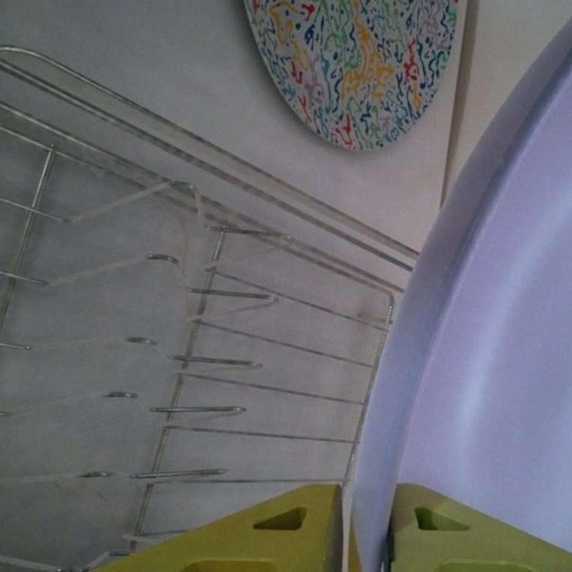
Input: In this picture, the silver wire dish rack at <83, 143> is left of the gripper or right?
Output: left
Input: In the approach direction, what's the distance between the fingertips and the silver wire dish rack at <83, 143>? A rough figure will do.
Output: 8 inches
